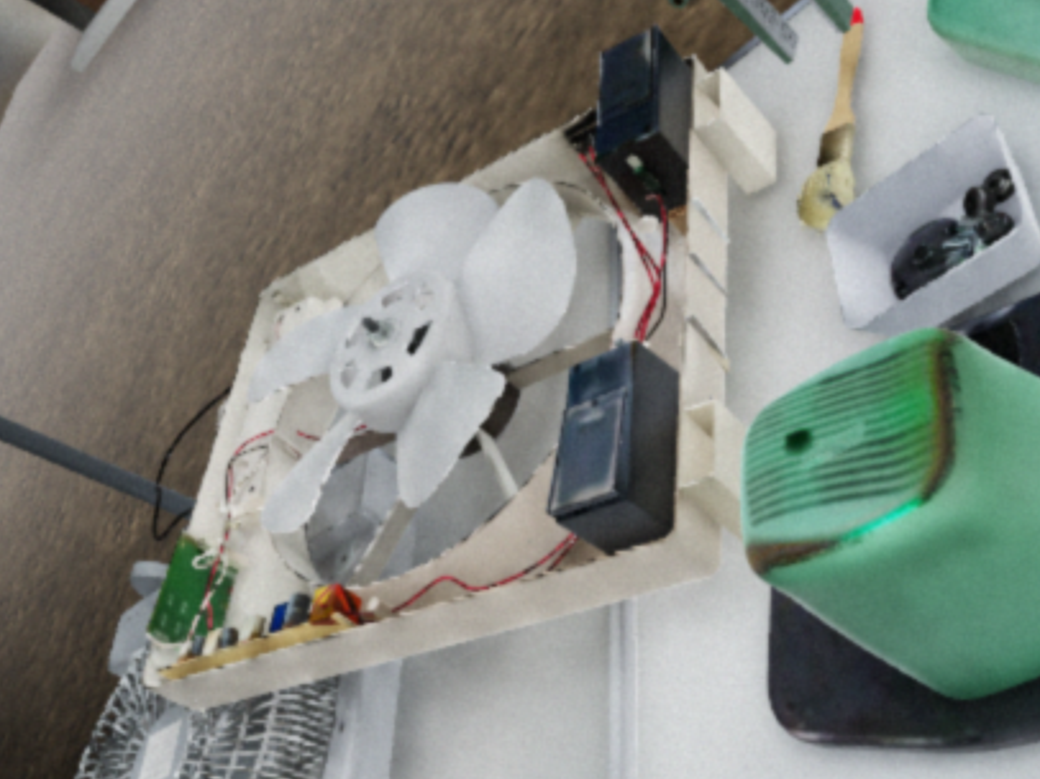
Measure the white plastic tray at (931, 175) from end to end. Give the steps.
True size: about 11.1 cm
Edges: (838, 290), (1022, 182)
Size in the image = sqrt((1022 - 838)^2 + (290 - 182)^2) = 213 px
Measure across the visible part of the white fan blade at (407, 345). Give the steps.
True size: about 28.1 cm
Edges: (269, 530), (532, 179)
Size in the image = sqrt((532 - 269)^2 + (530 - 179)^2) = 439 px
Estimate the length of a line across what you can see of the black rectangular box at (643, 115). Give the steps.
True size: about 13.7 cm
Edges: (639, 232), (647, 28)
Size in the image = sqrt((647 - 639)^2 + (232 - 28)^2) = 204 px
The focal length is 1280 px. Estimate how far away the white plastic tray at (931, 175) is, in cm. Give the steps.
Depth = focal length * true size / size in the image = 1280 * 11.1 / 213 = 66.7 cm
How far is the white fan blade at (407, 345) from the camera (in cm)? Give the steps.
Depth = focal length * true size / size in the image = 1280 * 28.1 / 439 = 81.9 cm
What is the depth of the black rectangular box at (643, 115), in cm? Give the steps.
Depth = focal length * true size / size in the image = 1280 * 13.7 / 204 = 86.0 cm
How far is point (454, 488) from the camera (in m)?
1.00
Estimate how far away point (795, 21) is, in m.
0.91
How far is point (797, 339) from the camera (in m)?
0.76
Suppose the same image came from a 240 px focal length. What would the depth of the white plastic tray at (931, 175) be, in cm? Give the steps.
Depth = focal length * true size / size in the image = 240 * 11.1 / 213 = 12.5 cm
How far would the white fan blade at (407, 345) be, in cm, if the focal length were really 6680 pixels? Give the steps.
Depth = focal length * true size / size in the image = 6680 * 28.1 / 439 = 427.6 cm
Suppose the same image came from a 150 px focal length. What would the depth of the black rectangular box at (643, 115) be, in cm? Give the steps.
Depth = focal length * true size / size in the image = 150 * 13.7 / 204 = 10.1 cm
